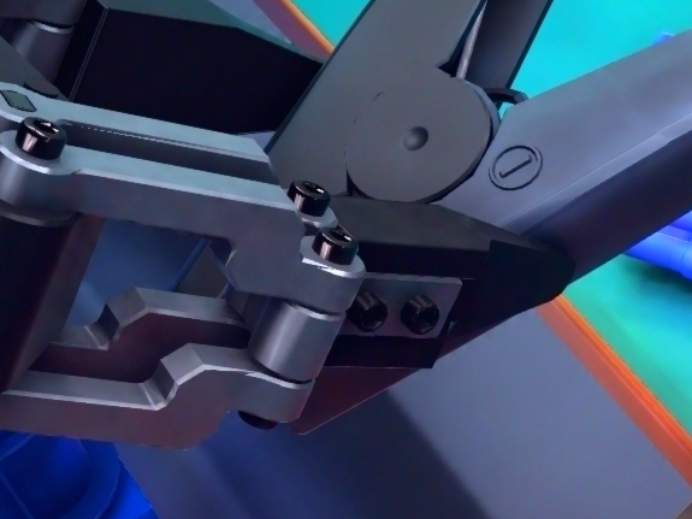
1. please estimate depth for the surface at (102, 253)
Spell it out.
One hundred seventy-three centimetres
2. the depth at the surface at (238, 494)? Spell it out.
One hundred fifty-six centimetres
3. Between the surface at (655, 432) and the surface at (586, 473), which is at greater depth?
The surface at (586, 473)
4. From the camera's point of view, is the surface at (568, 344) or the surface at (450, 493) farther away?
The surface at (450, 493)
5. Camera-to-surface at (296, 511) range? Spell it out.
One hundred fifty-four centimetres
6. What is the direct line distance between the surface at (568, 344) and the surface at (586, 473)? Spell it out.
Eighty-seven centimetres
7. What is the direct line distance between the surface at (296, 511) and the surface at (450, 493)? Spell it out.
Ten centimetres
